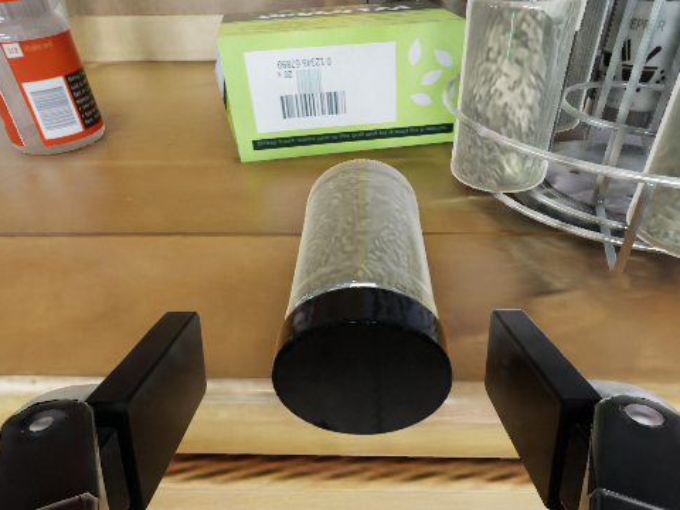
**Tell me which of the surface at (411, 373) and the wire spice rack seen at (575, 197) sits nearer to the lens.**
The surface at (411, 373), I think.

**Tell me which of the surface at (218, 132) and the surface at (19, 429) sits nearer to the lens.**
The surface at (19, 429), I think.

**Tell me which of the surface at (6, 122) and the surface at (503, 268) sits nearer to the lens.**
The surface at (503, 268), I think.

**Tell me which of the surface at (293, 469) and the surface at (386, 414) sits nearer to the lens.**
The surface at (386, 414), I think.

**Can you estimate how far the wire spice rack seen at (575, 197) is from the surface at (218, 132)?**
Best guess: 22.2cm.

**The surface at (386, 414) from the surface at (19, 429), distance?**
roughly 8.3cm

